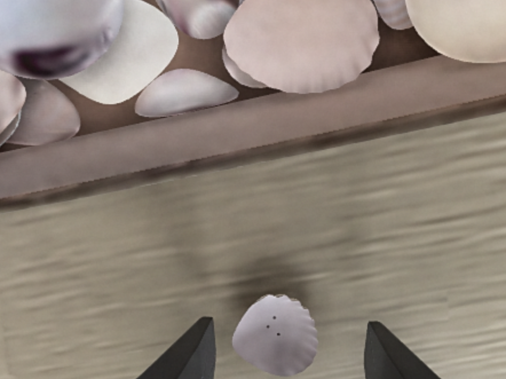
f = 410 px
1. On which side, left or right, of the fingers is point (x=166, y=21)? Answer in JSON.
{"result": "left"}
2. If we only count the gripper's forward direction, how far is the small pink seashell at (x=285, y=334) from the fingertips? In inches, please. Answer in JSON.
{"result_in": 0.4}
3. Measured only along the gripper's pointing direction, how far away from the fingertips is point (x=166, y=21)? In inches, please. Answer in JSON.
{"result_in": 0.3}
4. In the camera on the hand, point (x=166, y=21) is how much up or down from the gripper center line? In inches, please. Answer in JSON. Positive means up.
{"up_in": 3.0}
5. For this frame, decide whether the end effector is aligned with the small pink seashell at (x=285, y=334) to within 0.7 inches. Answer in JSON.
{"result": true}
